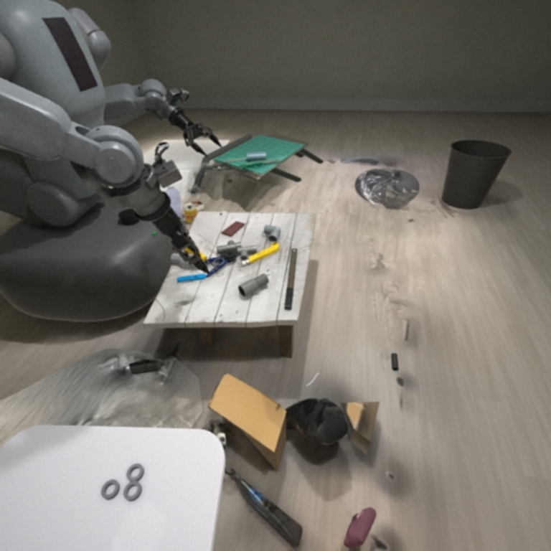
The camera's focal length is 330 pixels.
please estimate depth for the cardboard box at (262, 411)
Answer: 69.2 centimetres from the camera.
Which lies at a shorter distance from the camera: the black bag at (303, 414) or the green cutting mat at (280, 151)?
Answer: The black bag is in front.
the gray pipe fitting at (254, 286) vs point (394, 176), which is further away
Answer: Probably point (394, 176).
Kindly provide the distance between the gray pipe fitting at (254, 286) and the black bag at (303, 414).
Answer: About 32.1 centimetres, straight-line.
